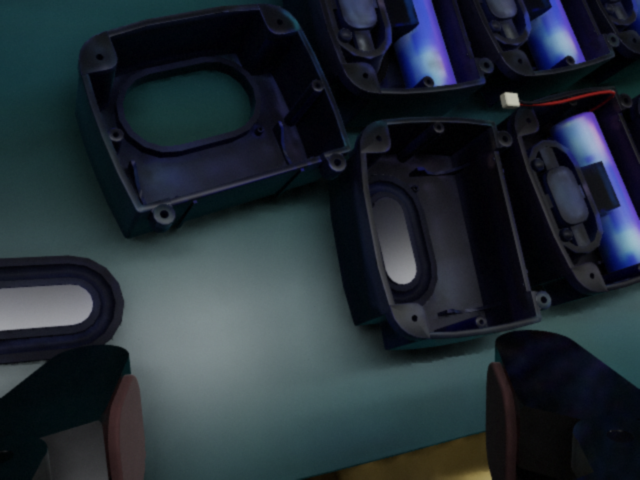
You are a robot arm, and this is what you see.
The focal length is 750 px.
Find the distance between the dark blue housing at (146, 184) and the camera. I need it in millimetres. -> 247 mm
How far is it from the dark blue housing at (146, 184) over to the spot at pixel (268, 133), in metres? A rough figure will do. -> 0.05 m
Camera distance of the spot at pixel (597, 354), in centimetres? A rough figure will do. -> 30 cm
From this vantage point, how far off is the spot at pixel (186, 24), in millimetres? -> 241 mm
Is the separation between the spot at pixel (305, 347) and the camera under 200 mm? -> No
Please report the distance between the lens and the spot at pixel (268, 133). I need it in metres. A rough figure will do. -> 0.27 m
